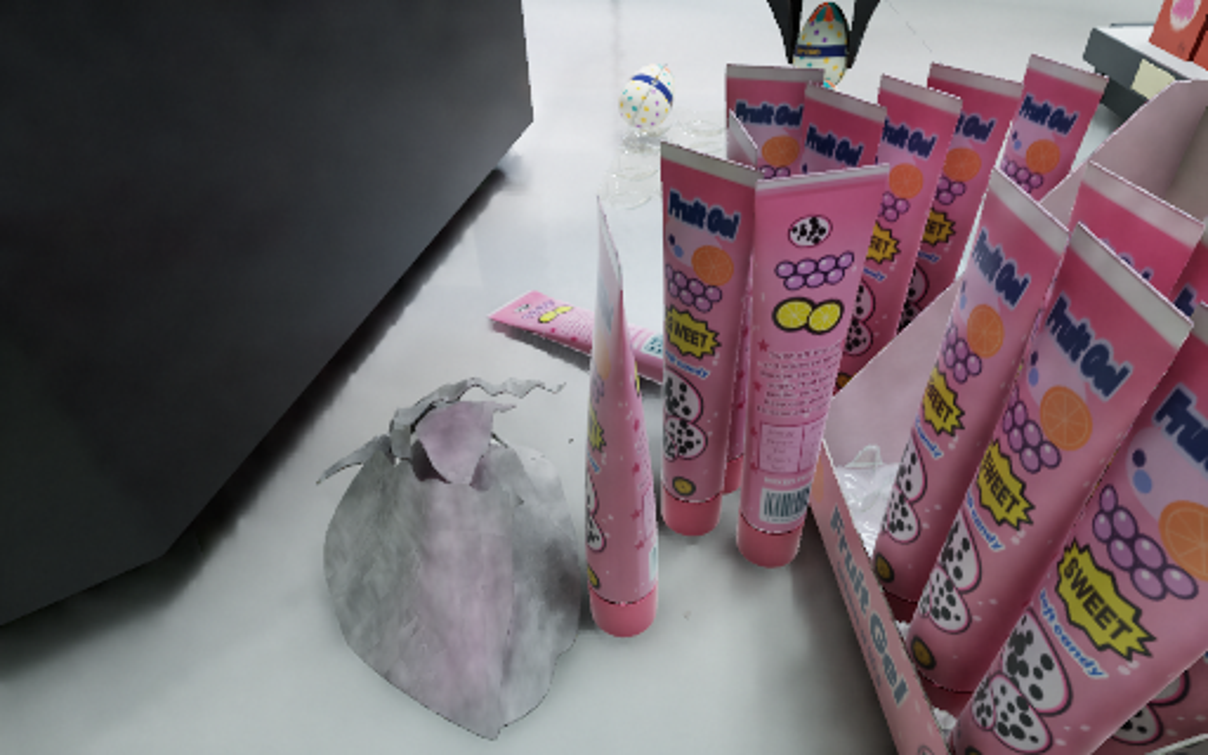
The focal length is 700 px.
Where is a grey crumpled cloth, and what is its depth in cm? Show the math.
Pixel: (454, 513)
Edges: (437, 389), (463, 728)
Apparent size = √((463 − 437)² + (728 − 389)²) = 340 px
Real size ≈ 11.6 cm
Distance = focal length × real size / apparent size = 700 × 11.6 / 340 = 23.9 cm
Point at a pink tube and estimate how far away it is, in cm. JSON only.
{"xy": [616, 588], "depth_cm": 23.3}
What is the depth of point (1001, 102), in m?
0.25
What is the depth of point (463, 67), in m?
0.46
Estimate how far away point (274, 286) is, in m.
0.29
